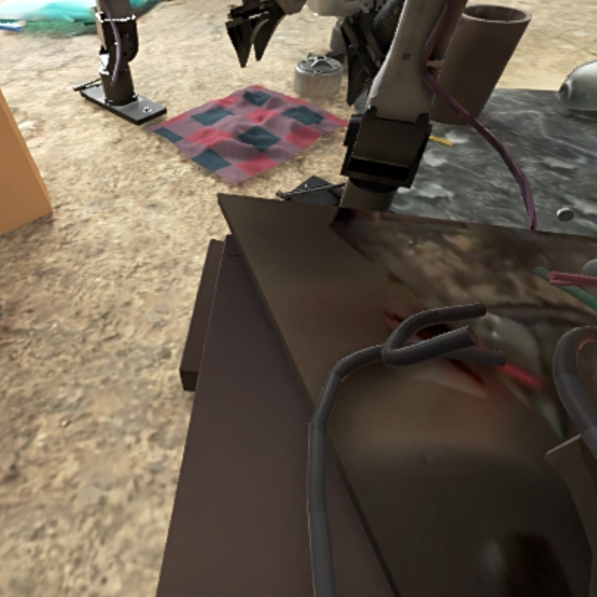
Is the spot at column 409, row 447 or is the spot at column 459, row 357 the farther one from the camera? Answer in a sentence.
My answer is the spot at column 459, row 357.
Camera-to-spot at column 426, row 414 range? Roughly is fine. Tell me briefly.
Depth: 0.22 m.
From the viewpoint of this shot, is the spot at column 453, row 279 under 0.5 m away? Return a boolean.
true
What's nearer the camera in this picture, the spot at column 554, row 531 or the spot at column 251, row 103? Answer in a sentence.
The spot at column 554, row 531 is in front.
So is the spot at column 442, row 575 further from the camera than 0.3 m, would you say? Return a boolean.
false
